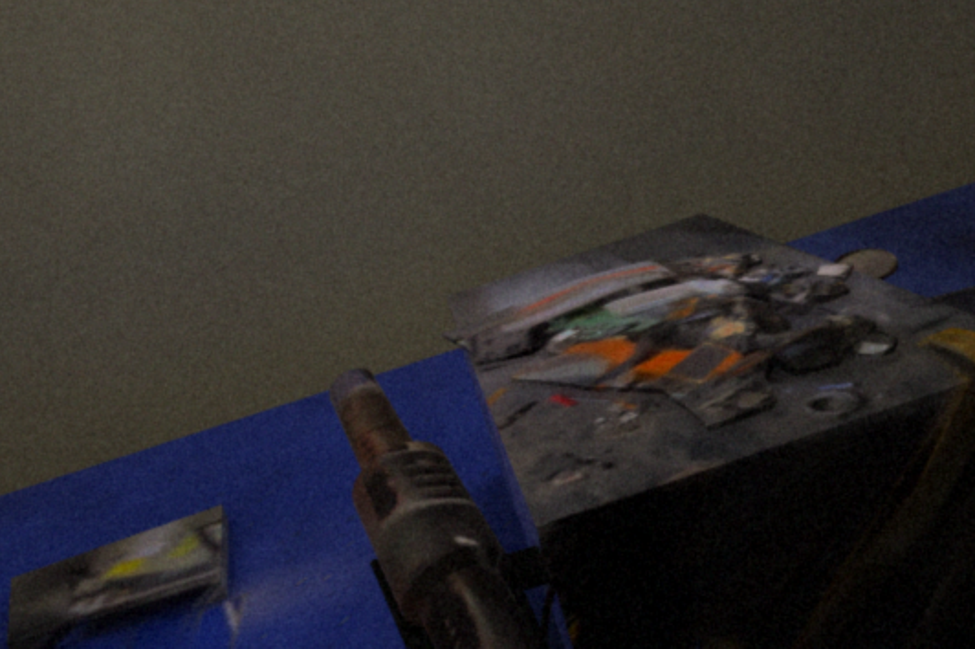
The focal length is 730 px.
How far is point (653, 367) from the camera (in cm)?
30.2
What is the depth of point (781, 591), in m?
0.255
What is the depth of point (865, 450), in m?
0.244
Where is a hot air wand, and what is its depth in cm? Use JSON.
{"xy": [462, 583], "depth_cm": 23.0}
